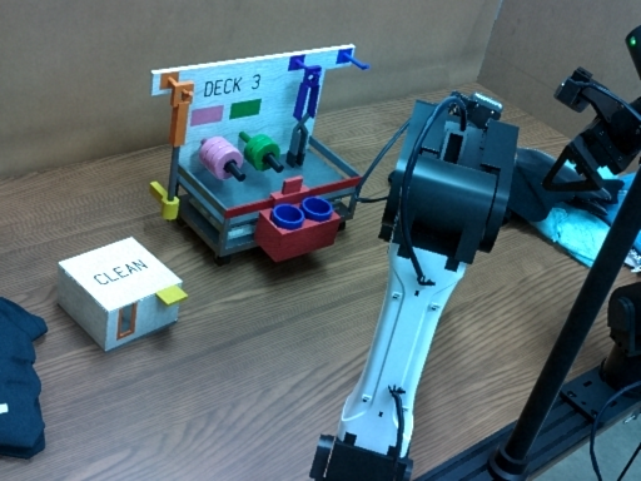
- distance camera the pink disc at 225,152
- Around 119.7 cm
- Quick one: depth of the box at 102,282?
- Around 105.9 cm
- Estimate the distance from the camera to the tumbler at 318,209.
- Around 125.3 cm
- Where along the depth axis is the caddy at 277,243, counting from the camera?
- Around 119.0 cm
